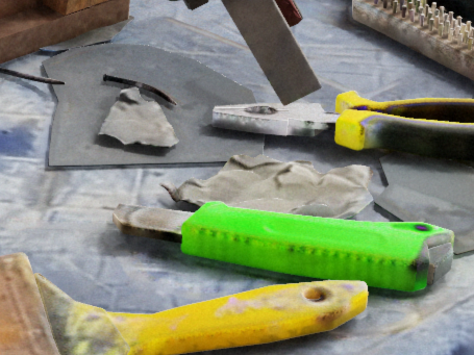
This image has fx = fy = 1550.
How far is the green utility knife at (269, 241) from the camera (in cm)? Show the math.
True size ≈ 15.3 cm
Endpoints: (115, 225), (452, 260)
Apparent size = √((452 - 115)² + (260 - 225)²) = 339 px
Distance = focal length · true size / apparent size = 1550 · 15.3 / 339 = 70.0 cm
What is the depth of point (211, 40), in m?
0.895
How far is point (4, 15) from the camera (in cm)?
86.0
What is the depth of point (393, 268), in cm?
68.3
